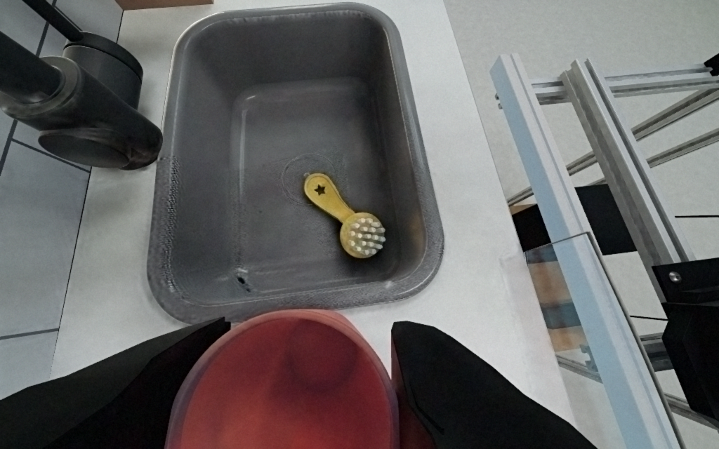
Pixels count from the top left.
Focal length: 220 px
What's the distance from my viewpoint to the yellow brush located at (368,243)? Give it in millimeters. I'd say 188 millimeters.
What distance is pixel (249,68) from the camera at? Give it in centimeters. Looks like 22.5 centimeters.
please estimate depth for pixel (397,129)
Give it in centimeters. About 17.6 centimeters from the camera.
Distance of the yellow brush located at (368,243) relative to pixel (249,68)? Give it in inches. I get 8.3 inches.
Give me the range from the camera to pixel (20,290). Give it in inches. About 4.5 inches.
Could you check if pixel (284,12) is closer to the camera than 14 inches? yes
